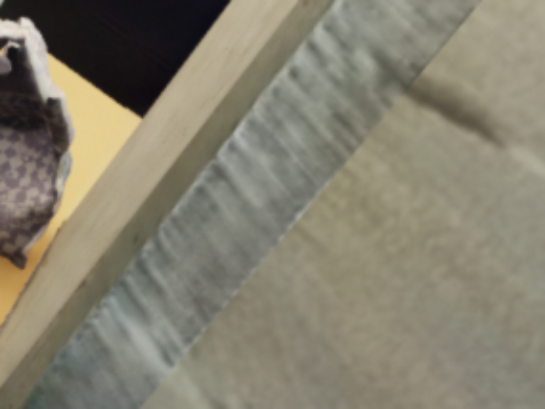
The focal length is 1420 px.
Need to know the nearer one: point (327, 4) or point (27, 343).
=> point (327, 4)
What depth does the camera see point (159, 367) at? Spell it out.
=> one thousand one hundred forty-eight millimetres
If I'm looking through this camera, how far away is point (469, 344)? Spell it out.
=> one thousand one hundred thirteen millimetres
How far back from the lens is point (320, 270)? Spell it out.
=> one thousand one hundred one millimetres
